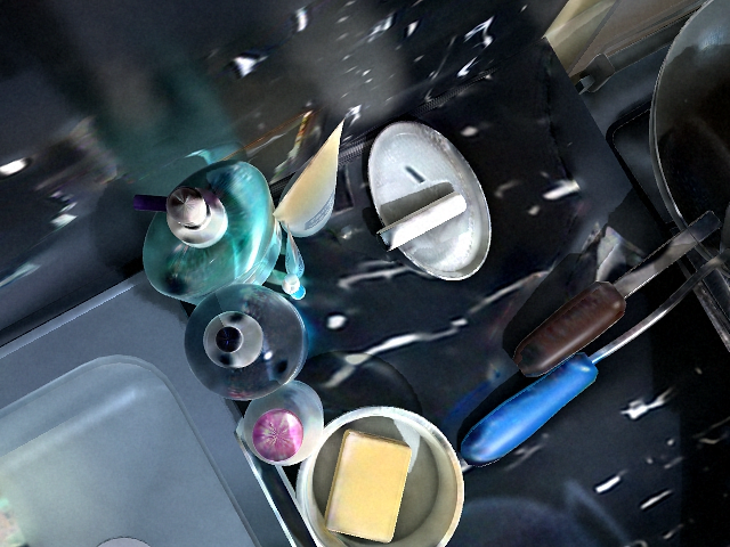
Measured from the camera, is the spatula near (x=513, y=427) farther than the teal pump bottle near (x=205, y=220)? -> yes
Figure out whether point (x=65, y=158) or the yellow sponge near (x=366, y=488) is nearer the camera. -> point (x=65, y=158)
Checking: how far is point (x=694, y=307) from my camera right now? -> 62.5 centimeters
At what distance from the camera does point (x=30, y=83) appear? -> 27.8 centimeters
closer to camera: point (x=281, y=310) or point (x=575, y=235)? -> point (x=281, y=310)
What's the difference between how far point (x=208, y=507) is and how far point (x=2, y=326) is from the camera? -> 15.7 centimeters
